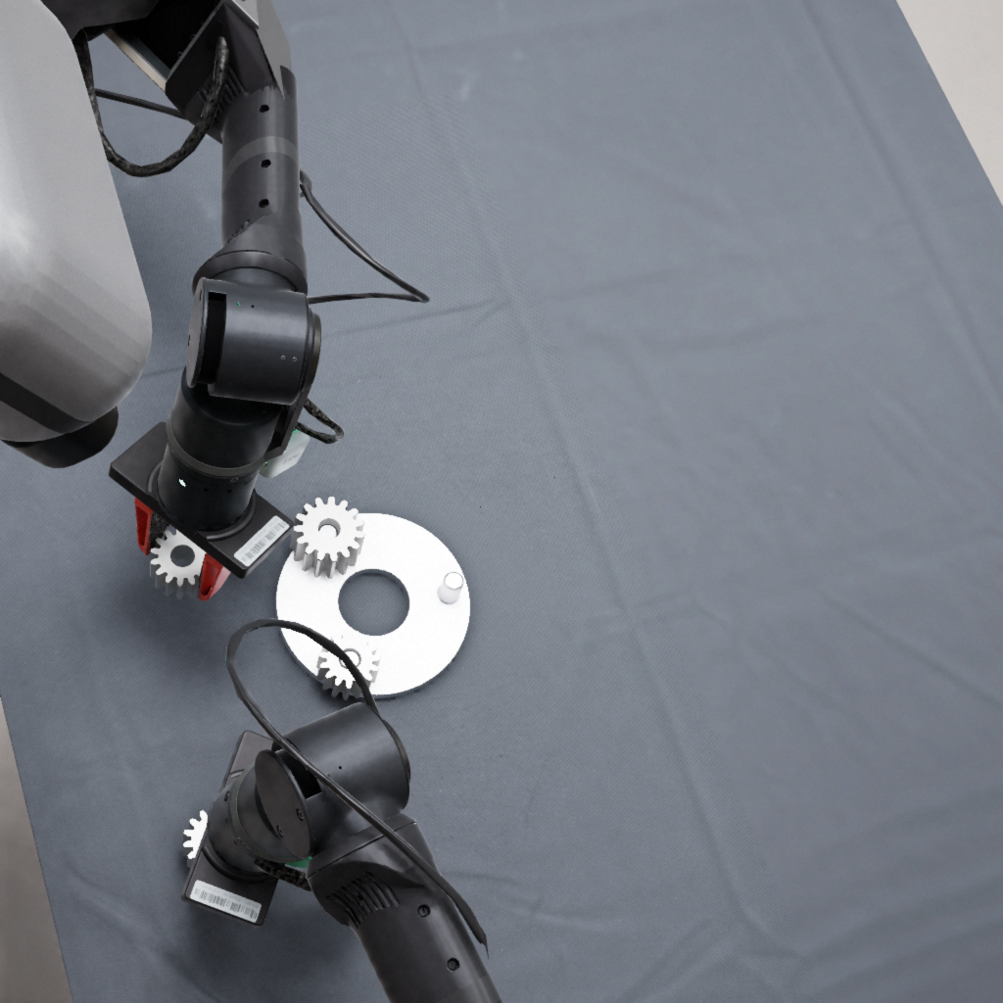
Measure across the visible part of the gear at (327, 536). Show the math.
True span: about 5.4 cm
Endpoints: (320, 575), (334, 502)
Span in pixels = sqrt((334 - 320)^2 + (575 - 502)^2) = 74 px
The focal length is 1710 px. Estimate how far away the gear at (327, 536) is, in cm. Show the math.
Distance = focal length * true span / span in pixels = 1710 * 5.4 / 74 = 124.8 cm
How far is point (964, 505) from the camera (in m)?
1.337
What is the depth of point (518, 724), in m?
1.200
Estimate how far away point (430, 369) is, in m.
1.305
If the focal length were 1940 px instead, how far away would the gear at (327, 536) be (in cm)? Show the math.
Distance = focal length * true span / span in pixels = 1940 * 5.4 / 74 = 141.6 cm
